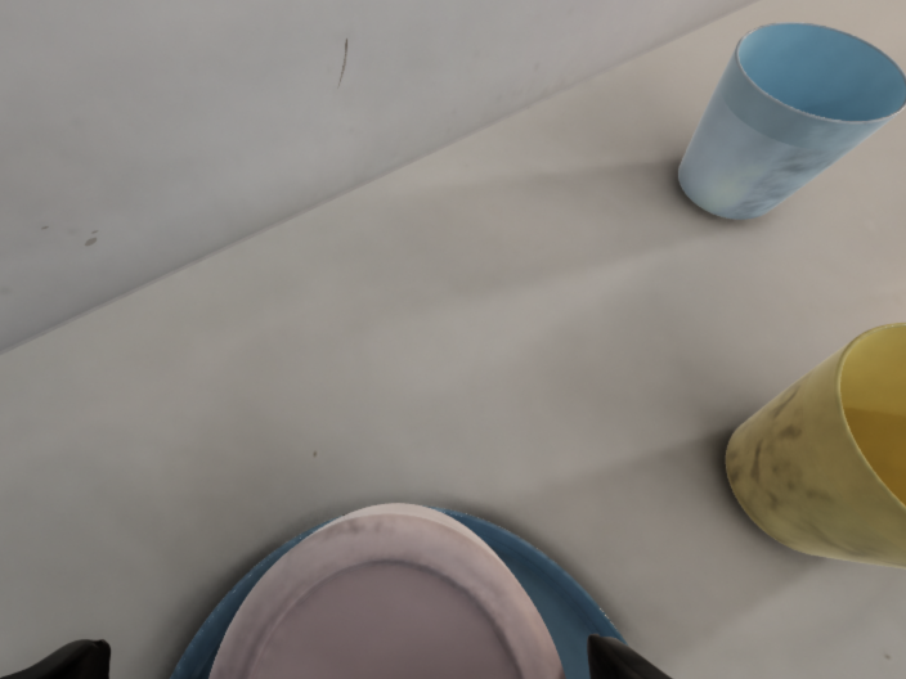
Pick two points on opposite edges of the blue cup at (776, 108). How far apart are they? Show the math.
Real span: about 7.5 cm
Opposite edges: (732, 52), (824, 170)
Apparent span = sqrt((824 - 732)^2 + (170 - 52)^2) = 150 px
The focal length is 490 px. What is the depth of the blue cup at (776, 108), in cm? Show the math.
Distance from the camera = focal length * real span / apparent span = 490 * 7.5 / 150 = 24.5 cm
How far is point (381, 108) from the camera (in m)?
0.271
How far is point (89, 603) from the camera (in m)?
0.196
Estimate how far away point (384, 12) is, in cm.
22.6
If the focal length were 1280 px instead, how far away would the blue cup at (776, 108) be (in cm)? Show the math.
Distance from the camera = focal length * real span / apparent span = 1280 * 7.5 / 150 = 64.0 cm
